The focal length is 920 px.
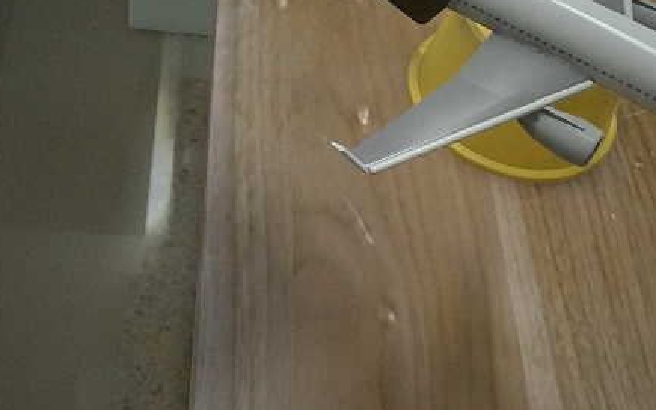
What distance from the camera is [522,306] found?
322 mm

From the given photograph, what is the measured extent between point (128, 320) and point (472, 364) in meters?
0.987

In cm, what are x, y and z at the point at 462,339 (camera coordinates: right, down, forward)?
(4.5, 4.5, 30.9)

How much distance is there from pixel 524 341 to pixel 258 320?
91mm

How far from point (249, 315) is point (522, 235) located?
10.9 centimetres

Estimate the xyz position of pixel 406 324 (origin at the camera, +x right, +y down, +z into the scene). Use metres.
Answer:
(0.026, 0.040, 0.309)

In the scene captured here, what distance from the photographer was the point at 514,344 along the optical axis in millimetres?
312

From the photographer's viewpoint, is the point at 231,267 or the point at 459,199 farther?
the point at 459,199

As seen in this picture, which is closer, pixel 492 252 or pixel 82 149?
pixel 492 252

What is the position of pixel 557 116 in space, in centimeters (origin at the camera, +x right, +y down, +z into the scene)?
(4.8, -1.8, 19.1)

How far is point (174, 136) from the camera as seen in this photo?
144.7 centimetres

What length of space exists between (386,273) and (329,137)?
6.4 centimetres

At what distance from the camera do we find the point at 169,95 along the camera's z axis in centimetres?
149.8

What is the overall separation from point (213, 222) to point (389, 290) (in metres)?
0.066

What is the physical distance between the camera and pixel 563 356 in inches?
12.30

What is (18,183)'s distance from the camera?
133.8cm

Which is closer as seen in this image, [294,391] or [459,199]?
[294,391]

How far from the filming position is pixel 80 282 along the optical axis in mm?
1256

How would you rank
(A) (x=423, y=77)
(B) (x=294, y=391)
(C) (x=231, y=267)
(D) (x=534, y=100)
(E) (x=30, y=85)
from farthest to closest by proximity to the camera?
(E) (x=30, y=85), (A) (x=423, y=77), (C) (x=231, y=267), (B) (x=294, y=391), (D) (x=534, y=100)

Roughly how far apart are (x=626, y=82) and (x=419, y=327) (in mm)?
139

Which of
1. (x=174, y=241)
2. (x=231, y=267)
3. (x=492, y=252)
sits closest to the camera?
(x=231, y=267)

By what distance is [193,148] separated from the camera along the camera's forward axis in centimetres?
143.9

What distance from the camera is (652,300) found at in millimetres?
334
